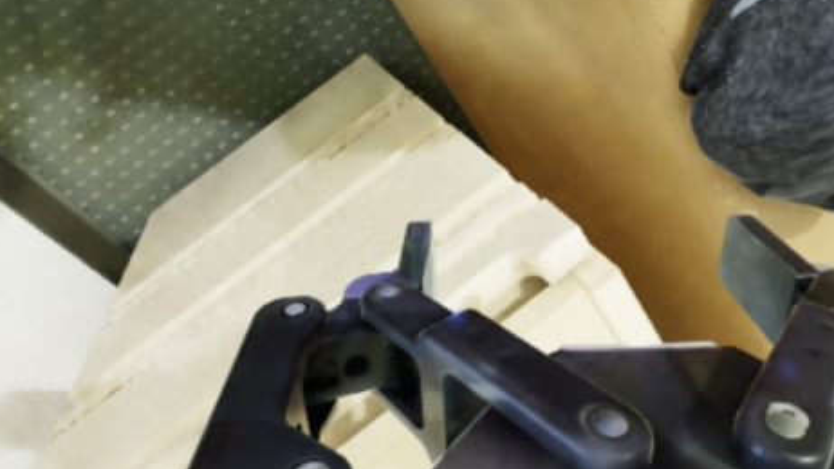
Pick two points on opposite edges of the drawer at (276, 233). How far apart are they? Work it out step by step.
Actual span: about 38.4 cm
Edges: (72, 388), (436, 112)
Span in the image = sqrt((436 - 72)^2 + (388 - 112)^2) = 457 px
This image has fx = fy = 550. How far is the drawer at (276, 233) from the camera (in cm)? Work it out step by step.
Distance from the camera = focal length * actual span / span in the image = 550 * 38.4 / 457 = 46.2 cm
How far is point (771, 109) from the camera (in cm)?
24.3
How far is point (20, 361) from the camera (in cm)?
56.2
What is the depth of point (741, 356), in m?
0.099
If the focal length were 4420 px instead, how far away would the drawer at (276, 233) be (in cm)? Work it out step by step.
Distance from the camera = focal length * actual span / span in the image = 4420 * 38.4 / 457 = 371.4 cm
